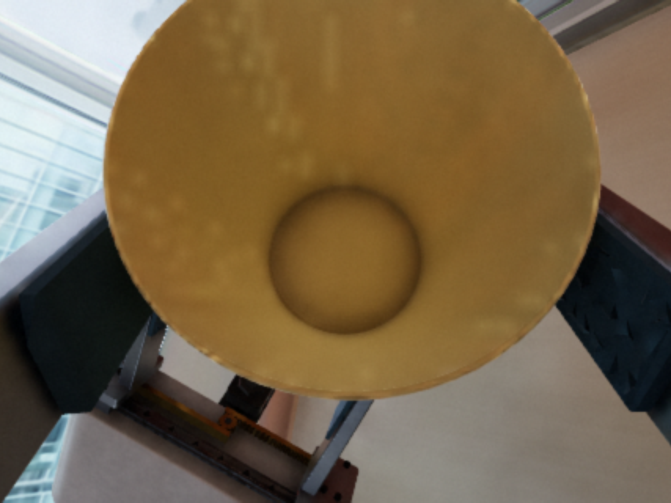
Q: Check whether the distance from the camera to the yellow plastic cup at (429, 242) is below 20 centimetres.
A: yes
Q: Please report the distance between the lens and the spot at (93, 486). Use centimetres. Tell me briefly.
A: Along the camera's viewing axis, the spot at (93, 486) is 22.9 centimetres out.
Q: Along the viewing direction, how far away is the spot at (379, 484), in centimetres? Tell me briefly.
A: The spot at (379, 484) appears at a camera distance of 52.6 centimetres.
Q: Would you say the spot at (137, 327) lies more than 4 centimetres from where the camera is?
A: yes
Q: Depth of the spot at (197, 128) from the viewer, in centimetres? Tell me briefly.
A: In camera coordinates, the spot at (197, 128) has a depth of 8.7 centimetres.
